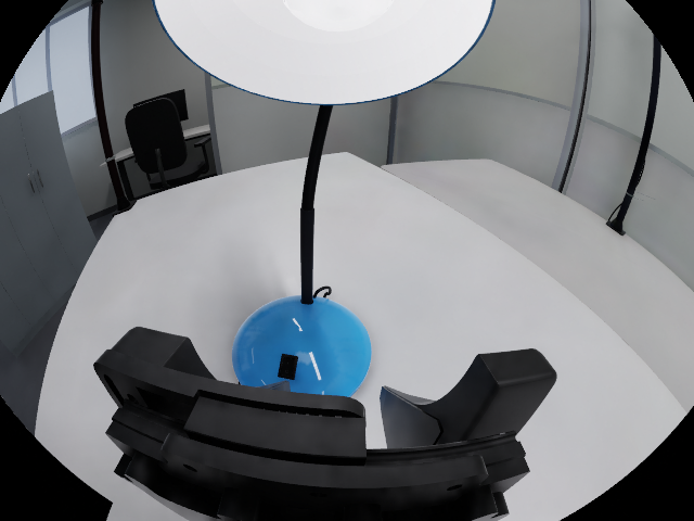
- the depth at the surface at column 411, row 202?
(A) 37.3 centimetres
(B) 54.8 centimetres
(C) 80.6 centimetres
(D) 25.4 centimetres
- B
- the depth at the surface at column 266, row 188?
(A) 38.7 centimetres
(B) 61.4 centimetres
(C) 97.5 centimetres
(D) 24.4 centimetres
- B
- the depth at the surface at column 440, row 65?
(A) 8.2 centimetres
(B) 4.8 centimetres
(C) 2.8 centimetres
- A
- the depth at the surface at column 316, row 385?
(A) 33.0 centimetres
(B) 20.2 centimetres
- B
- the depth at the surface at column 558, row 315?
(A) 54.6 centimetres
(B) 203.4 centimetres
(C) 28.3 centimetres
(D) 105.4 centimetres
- C
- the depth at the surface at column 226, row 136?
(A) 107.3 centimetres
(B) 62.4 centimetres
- A
